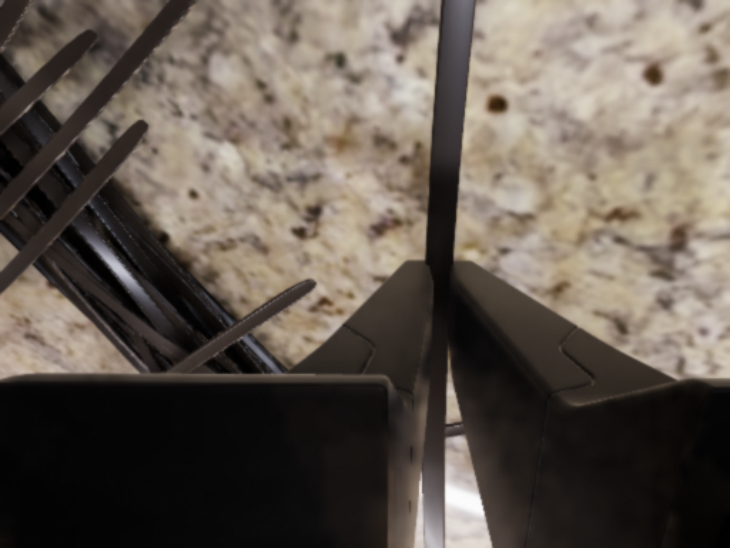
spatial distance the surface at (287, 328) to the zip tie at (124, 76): 8.6cm.
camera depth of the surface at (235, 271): 18.4cm.
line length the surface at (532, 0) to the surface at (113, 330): 15.5cm.
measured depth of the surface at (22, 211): 17.6cm.
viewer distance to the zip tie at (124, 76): 14.9cm.
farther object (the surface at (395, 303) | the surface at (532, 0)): The surface at (532, 0).
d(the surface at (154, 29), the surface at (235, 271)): 7.1cm.
